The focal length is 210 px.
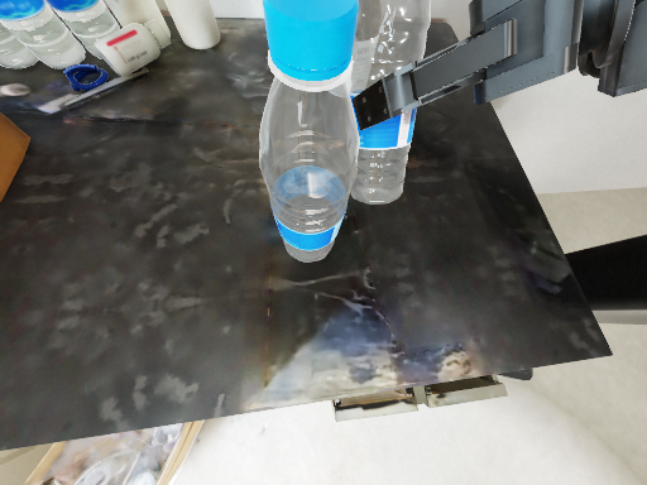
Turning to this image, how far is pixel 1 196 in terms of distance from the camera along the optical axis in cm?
26.2

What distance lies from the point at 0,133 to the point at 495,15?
0.518m

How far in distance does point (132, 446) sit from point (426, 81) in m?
1.112

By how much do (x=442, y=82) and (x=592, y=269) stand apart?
678 mm

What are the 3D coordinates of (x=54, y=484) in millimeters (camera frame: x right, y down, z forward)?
(-763, 688, 596)

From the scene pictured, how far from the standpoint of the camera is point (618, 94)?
0.380 ft

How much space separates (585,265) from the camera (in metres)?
0.504

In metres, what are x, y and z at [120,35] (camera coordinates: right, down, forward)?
(-0.303, -0.309, 0.314)

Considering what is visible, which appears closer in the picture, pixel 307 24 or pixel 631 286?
pixel 307 24

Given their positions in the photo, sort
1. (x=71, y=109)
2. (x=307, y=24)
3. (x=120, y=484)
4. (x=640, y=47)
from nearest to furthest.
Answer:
(x=307, y=24)
(x=640, y=47)
(x=71, y=109)
(x=120, y=484)

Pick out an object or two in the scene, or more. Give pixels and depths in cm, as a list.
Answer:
- tall white bottle [193,32]: 35.1 cm
- grey flat strip [78,100]: 31.5 cm
- clear water bottle [321,135]: 9.0 cm

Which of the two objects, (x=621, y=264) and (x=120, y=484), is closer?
(x=621, y=264)

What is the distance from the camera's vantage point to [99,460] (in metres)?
0.628

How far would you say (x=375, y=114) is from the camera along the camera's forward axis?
0.167m

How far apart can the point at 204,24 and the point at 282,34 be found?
45.4 centimetres

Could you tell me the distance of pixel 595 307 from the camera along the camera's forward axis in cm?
47.3

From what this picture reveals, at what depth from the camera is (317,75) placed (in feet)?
0.232

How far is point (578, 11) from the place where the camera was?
0.337 ft
